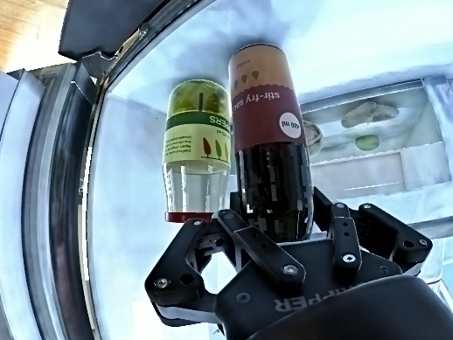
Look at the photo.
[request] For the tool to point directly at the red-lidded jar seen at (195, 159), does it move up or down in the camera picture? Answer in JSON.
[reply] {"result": "up"}
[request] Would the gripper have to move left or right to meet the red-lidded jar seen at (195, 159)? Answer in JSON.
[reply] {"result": "left"}
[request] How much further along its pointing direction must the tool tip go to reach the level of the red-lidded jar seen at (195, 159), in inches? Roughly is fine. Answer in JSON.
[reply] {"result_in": 1}
